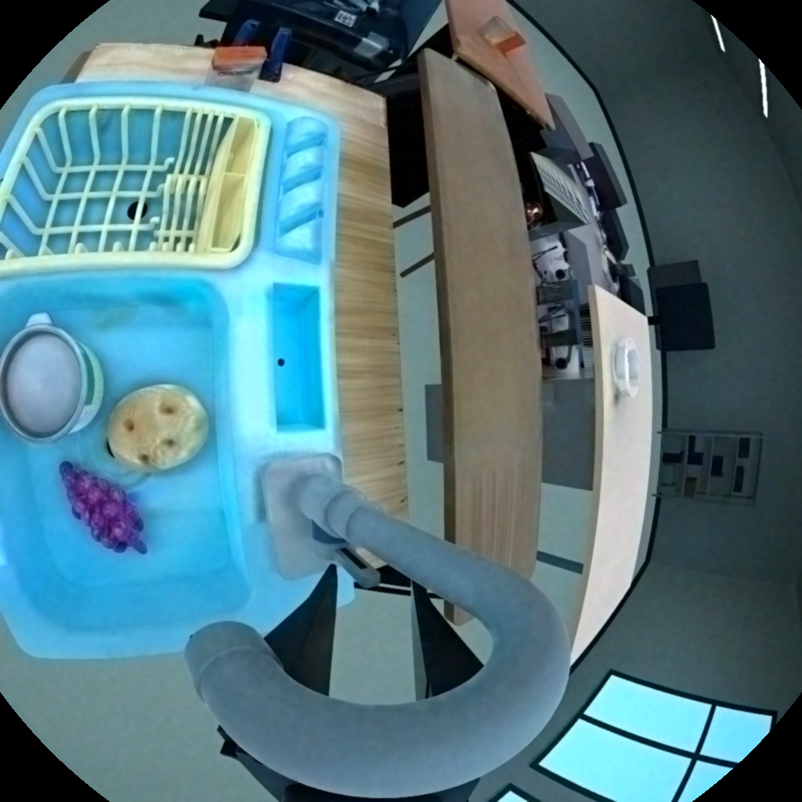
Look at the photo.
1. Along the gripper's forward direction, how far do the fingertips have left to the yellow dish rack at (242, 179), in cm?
4.8 centimeters
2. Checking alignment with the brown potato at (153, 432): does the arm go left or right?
left
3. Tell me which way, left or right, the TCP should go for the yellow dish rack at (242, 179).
left
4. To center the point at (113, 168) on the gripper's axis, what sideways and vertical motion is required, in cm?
19.9 centimeters left / 25.5 centimeters up
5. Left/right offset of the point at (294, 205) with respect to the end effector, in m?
0.052 meters left
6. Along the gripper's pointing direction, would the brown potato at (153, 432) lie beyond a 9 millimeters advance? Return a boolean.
true
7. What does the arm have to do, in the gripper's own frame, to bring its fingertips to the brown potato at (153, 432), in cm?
13.4 centimeters left / 6.4 centimeters up / 2.3 centimeters forward
